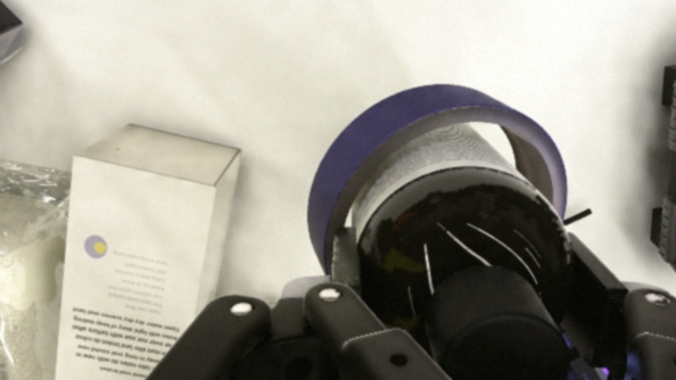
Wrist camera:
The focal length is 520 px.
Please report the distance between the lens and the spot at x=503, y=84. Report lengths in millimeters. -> 257 millimeters.
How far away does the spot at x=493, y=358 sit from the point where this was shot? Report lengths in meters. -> 0.103 meters.
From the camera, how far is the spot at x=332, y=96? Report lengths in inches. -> 10.2 inches.
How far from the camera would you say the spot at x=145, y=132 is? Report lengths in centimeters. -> 25.6 centimeters.
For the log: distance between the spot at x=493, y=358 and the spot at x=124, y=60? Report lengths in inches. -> 8.8 inches.
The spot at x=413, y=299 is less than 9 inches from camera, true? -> Yes.
